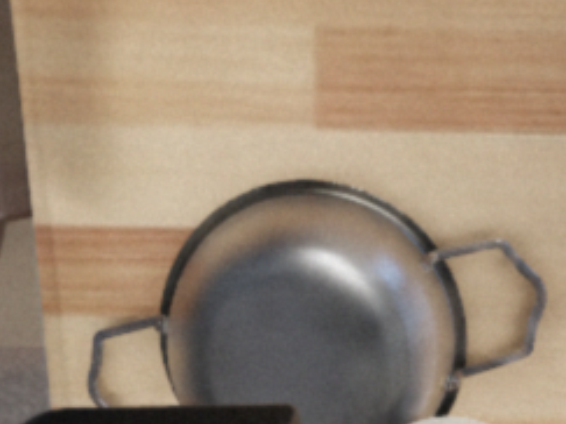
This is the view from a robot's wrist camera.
need distance the silver metal pan @ (283, 322) to point (17, 64)
Answer: about 114 mm
How far away from the viewer does the silver metal pan @ (283, 322) sit?
Answer: about 197 mm
How far does the camera sit from point (443, 362)?
Answer: about 204 mm
Camera distance of point (159, 208)?
Answer: about 231 mm
